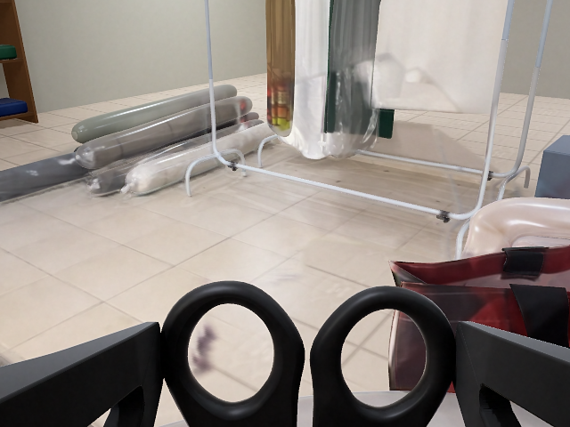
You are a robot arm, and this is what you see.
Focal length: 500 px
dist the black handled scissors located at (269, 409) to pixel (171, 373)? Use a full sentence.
The vector from the black handled scissors located at (269, 409) to pixel (171, 373) has a length of 2.2 cm.
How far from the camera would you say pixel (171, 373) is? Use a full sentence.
From the viewpoint of this photo, pixel (171, 373) is 10.5 cm away.
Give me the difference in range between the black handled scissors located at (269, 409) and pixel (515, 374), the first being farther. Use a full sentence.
The additional distance from the camera to the black handled scissors located at (269, 409), beyond pixel (515, 374), is 2.6 cm.
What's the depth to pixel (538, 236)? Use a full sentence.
From where the picture was taken, pixel (538, 236) is about 60.0 cm away.
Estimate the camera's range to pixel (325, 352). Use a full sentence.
Relative to the camera, pixel (325, 352) sits at a depth of 10.5 cm.
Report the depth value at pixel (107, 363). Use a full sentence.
The camera sees pixel (107, 363) at a depth of 7.6 cm.
